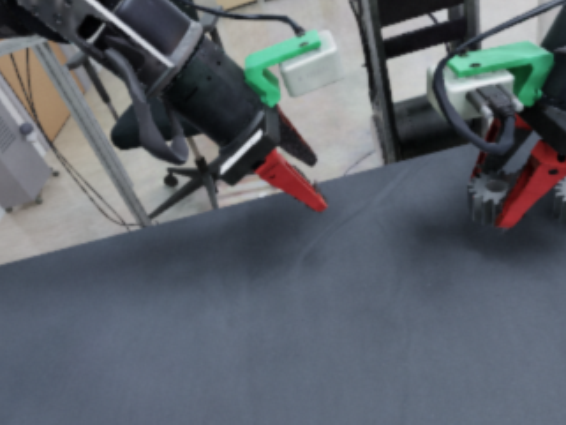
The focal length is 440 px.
Distance from camera to the spot at pixel (92,304) minus distance to the spot at pixel (261,334): what is it?
Answer:
0.08 m
Distance from camera to the spot at pixel (235,228) minus distance to the silver gear @ (489,189): what is it?
Answer:
0.12 m
Distance from camera to the spot at pixel (184,360) minus distance to the spot at pixel (531,119): what is it?
Answer:
0.08 m
how far past the spot at pixel (443,108) is the spot at pixel (228,404), depth-wise
Answer:
0.11 m
Distance, the spot at pixel (443,108) to the silver gear @ (489,189)?
Answer:
0.16 m
How far would I have to move to get from the spot at pixel (531,119) to the spot at pixel (184,360) in a straight line?
Answer:
0.32 m
